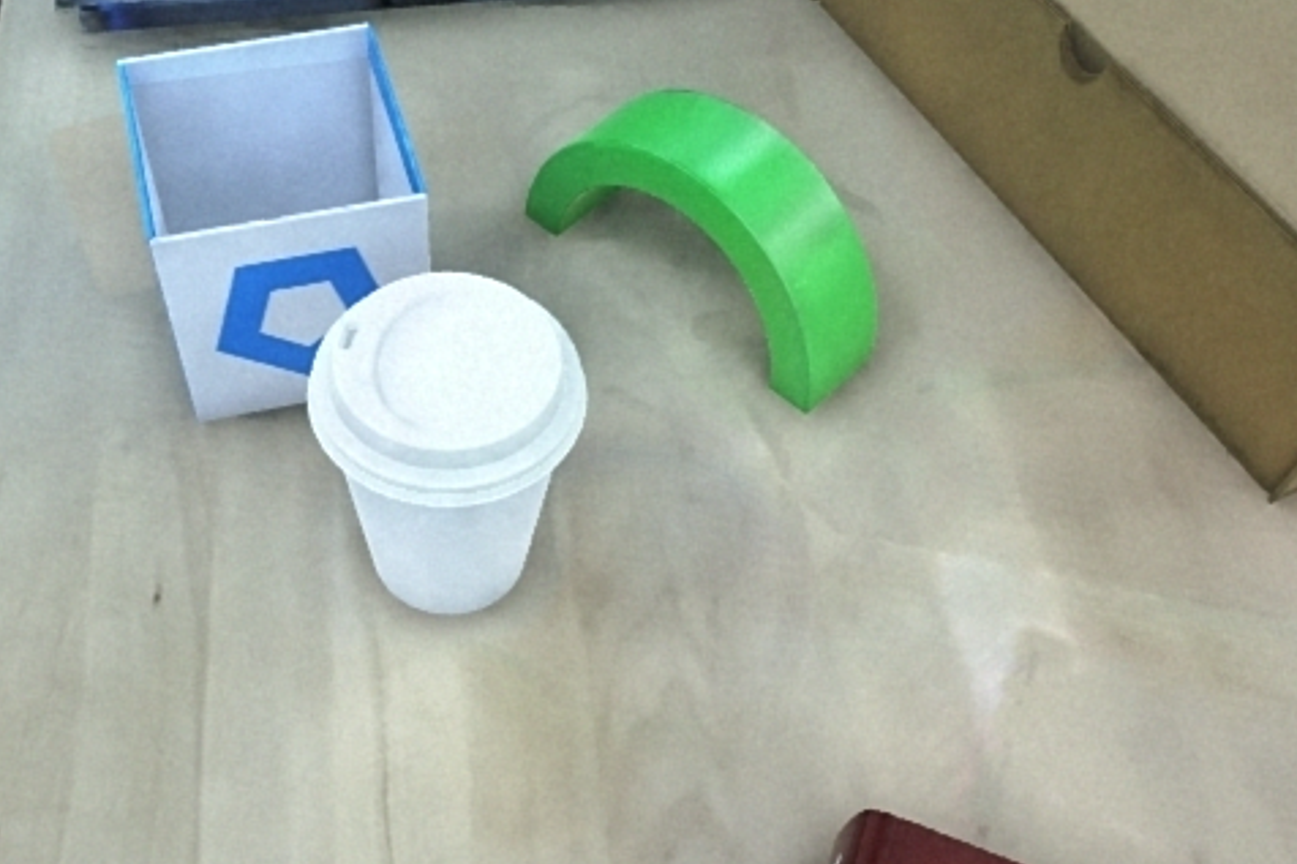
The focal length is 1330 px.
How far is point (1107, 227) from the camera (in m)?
0.514
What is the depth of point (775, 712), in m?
0.439
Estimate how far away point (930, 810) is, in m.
0.422
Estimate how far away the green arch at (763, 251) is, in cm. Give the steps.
True span ≈ 13.1 cm
Opposite edges: (588, 128), (874, 330)
Span in the image = √((874 - 588)² + (330 - 128)²) = 350 px
Depth = focal length · true span / span in the image = 1330 · 13.1 / 350 = 49.8 cm
